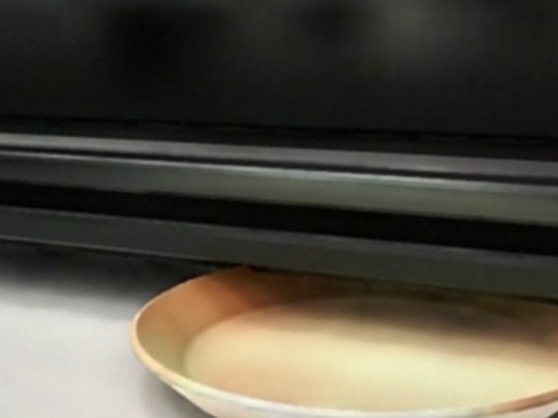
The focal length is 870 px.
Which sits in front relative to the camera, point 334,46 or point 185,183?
Point 185,183, I think.
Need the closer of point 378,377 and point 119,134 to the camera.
Point 378,377, by the look of it.
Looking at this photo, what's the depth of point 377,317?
0.184m.
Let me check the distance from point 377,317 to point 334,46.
Just about 0.105m.
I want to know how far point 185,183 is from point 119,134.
About 0.124m, straight-line.
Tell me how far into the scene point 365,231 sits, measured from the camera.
0.175m.
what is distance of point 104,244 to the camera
0.197m or so.
